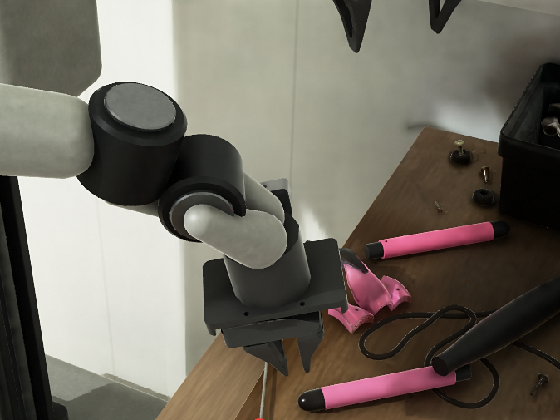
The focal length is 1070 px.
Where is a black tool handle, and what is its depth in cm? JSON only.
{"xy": [494, 336], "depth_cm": 92.3}
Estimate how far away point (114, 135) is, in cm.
65.0
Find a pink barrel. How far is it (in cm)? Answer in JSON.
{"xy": [415, 243], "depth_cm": 105.9}
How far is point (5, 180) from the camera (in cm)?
126.1
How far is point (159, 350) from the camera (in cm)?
180.9
